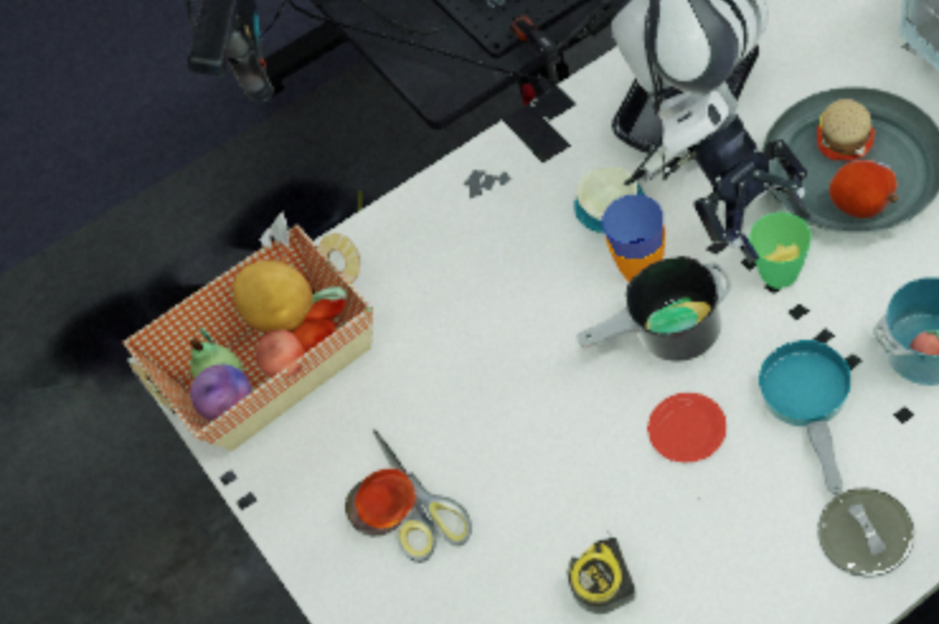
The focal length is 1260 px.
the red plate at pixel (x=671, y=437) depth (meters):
1.56
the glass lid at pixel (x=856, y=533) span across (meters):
0.11
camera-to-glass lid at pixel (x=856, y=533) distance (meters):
1.47
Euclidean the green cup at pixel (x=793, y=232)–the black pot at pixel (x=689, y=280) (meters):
0.15
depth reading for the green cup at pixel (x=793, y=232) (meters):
1.63
